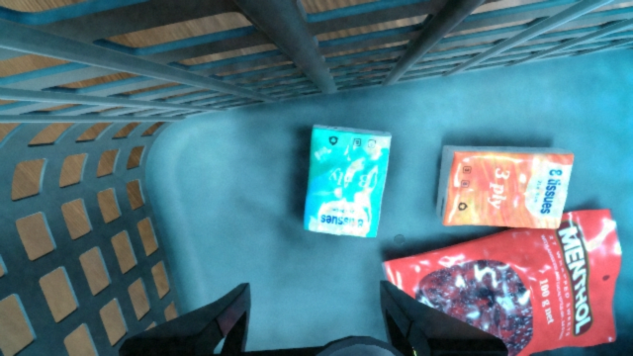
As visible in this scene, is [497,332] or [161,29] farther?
[161,29]

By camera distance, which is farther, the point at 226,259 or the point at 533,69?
the point at 226,259

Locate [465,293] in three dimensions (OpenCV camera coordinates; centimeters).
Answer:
(10.4, 8.0, 22.2)

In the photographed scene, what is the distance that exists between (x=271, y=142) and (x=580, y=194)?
0.219 meters

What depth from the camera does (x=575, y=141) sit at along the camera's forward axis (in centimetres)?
21.1

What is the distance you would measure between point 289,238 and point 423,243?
0.103 meters

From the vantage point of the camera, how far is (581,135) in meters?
0.210

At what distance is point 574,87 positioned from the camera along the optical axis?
0.666 feet

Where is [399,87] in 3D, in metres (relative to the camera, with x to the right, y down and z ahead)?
(0.054, -0.059, 0.207)

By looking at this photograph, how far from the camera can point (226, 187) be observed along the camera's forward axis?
0.244m

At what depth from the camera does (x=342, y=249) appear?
24.8cm

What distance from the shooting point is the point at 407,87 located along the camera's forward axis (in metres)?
0.208

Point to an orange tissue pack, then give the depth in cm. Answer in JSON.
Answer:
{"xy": [499, 192], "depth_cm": 19.9}

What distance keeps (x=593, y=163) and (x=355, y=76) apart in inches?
7.25

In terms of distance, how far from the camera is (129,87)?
0.097 m

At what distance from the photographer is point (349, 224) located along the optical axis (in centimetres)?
21.4

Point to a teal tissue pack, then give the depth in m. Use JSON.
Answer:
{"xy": [346, 199], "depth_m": 0.210}

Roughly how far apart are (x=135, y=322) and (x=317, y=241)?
0.442 ft

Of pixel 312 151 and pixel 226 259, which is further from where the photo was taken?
pixel 226 259
